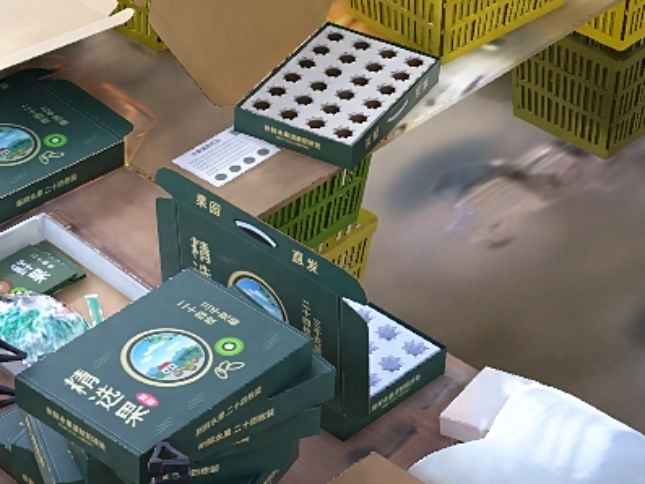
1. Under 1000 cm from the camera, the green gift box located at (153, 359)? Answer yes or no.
Yes
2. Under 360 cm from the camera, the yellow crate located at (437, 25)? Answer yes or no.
No
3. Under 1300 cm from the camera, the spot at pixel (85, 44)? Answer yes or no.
Yes
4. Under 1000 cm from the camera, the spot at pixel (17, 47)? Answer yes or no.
Yes
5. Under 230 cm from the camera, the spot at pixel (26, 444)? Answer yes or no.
No
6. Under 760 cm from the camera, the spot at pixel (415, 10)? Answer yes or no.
Yes
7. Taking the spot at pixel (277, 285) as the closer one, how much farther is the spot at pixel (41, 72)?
99 cm
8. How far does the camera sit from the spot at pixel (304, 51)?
576 cm
